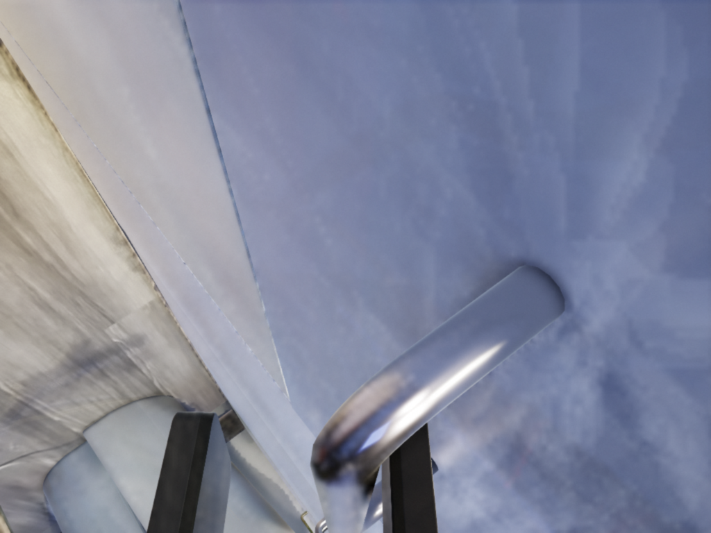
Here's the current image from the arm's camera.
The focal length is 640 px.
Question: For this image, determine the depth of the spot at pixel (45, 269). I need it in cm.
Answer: 115.3 centimetres

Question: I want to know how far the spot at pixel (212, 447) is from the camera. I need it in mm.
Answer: 101 millimetres

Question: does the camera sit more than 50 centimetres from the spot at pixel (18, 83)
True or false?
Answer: true

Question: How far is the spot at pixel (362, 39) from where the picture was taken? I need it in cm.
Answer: 7.0 centimetres

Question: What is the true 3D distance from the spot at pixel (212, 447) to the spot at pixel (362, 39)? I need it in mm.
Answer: 66 millimetres

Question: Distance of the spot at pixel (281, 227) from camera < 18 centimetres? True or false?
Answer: true

